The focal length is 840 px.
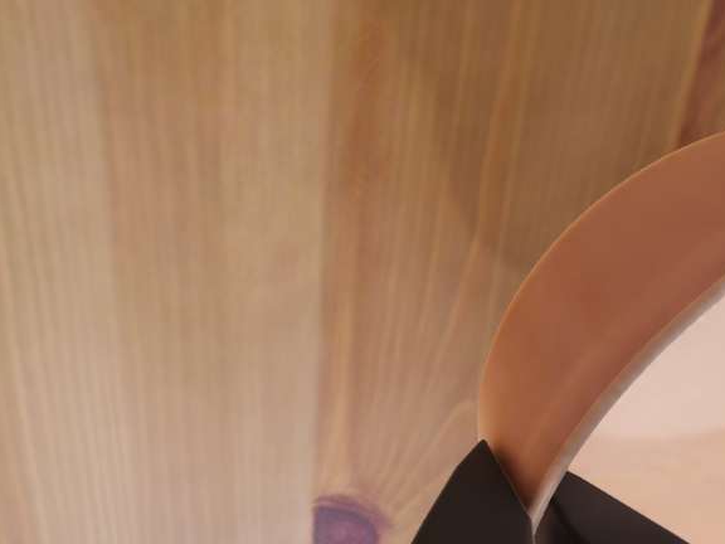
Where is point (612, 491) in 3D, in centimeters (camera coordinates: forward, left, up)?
(20.0, -5.8, -5.1)

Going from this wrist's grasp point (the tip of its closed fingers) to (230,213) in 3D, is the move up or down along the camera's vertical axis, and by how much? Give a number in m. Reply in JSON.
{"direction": "up", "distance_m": 0.049}

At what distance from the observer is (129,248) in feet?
0.583

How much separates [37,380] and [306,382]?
0.212 feet

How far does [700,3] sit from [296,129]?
0.099 meters

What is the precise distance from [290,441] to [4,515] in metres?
0.072

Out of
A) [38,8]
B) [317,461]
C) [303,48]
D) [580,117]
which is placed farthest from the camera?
[317,461]

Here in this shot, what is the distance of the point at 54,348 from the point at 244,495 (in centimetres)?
6.9

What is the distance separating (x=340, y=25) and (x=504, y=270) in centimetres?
7.8

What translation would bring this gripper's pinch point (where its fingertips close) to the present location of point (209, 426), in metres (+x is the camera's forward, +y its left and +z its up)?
(0.062, 0.061, -0.002)

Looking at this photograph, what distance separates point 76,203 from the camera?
0.169 m

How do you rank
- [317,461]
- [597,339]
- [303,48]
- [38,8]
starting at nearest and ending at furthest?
[597,339], [38,8], [303,48], [317,461]

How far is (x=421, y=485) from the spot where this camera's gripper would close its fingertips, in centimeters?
10.1

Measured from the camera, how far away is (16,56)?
15.2cm

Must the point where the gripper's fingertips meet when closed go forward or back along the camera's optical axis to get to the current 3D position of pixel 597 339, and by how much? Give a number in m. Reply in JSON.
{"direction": "back", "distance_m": 0.025}

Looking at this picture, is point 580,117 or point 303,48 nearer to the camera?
point 303,48

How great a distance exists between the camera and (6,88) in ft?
0.506

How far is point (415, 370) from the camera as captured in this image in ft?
0.728

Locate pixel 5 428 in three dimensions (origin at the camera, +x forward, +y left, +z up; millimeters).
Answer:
(188, 81, -36)

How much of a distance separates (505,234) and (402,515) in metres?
0.091

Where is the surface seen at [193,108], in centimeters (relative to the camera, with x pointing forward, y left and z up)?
(16.8, 3.4, 3.3)

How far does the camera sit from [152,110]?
16.6 centimetres

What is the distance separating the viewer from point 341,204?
191mm

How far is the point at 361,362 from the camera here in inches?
8.43

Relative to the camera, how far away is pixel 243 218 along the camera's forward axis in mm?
184

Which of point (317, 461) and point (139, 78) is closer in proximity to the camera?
point (139, 78)

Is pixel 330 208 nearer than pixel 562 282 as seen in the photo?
No
